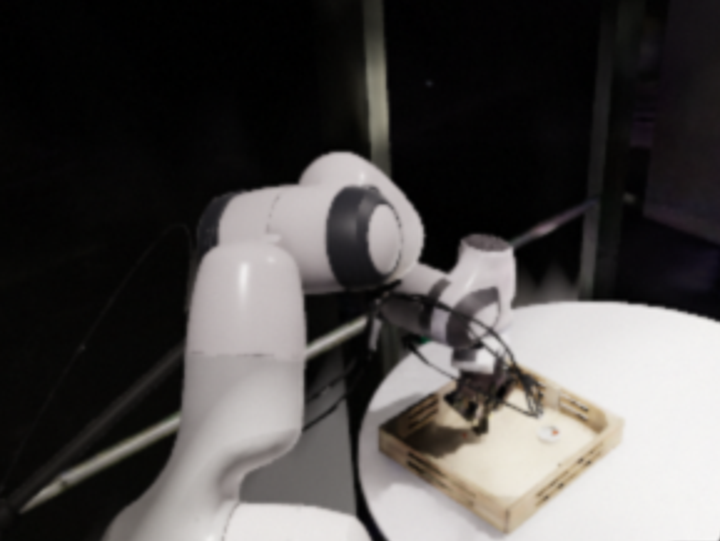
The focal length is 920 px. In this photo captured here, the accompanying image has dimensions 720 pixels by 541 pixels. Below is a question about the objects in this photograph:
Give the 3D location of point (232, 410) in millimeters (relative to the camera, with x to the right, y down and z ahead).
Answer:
(-111, 126, 833)

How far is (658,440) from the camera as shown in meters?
1.492

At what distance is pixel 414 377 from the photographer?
1.677 m

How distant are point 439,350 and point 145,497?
95.3 centimetres

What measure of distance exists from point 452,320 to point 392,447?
0.313m

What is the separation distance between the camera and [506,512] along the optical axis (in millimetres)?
1301

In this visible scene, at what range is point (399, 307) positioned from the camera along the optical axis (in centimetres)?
130.5

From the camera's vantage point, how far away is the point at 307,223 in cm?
91.3

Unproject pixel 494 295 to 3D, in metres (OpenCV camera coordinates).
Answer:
(0.191, 0.036, 1.293)

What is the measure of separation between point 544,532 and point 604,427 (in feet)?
0.802

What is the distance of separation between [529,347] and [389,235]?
0.899 m

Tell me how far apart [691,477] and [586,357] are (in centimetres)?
35.9

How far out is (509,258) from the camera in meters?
1.314

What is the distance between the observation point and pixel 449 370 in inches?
66.64

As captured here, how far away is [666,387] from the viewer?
5.308 feet

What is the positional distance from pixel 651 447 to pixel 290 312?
86.1cm

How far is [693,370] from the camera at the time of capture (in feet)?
5.450

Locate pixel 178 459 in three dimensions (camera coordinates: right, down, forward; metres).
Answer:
(-0.163, 0.173, 0.850)
